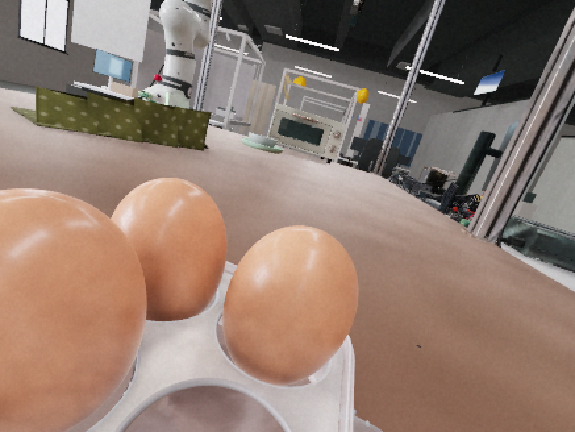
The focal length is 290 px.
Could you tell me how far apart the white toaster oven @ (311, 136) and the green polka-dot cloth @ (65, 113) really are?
109.6 cm

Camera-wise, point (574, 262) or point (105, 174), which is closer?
point (105, 174)

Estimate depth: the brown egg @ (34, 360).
4.4 cm

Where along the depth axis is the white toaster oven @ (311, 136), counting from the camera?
141.4 cm

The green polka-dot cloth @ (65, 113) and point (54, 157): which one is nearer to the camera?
point (54, 157)

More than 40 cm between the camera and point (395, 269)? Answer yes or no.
no

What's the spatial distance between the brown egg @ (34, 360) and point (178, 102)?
119.6 cm

